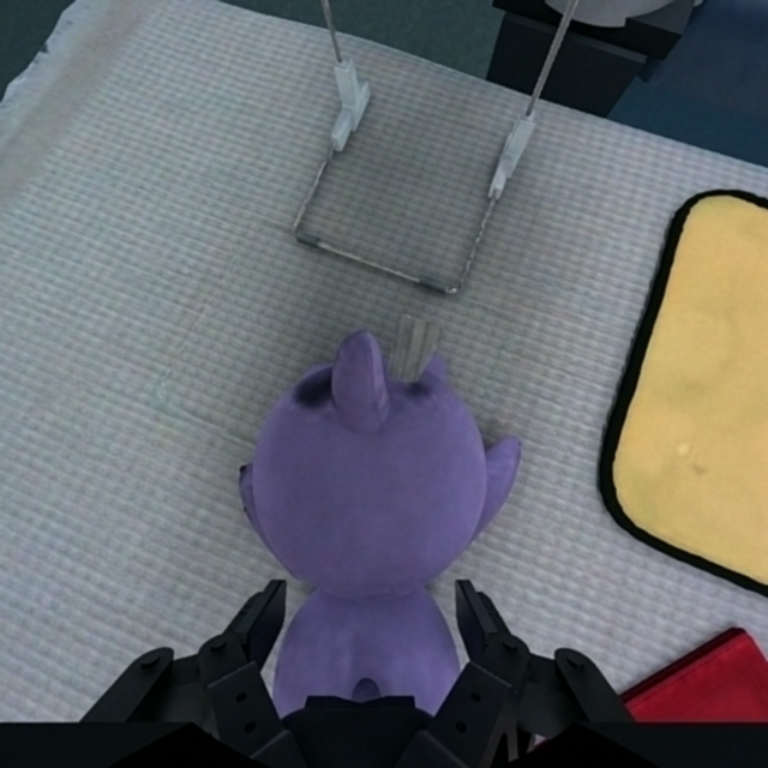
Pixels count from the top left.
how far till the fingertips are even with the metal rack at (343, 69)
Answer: 1.1 cm
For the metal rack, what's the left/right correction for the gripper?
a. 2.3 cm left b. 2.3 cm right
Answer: a
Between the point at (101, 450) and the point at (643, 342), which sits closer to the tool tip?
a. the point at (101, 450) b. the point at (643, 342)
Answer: a
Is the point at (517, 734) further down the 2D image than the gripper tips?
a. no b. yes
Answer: b
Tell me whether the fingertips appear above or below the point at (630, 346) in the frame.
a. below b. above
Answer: a
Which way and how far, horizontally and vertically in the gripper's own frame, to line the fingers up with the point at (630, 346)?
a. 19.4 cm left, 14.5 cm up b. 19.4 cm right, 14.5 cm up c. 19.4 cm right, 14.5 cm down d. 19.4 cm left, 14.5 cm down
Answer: b
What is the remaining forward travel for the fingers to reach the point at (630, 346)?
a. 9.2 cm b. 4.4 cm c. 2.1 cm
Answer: b
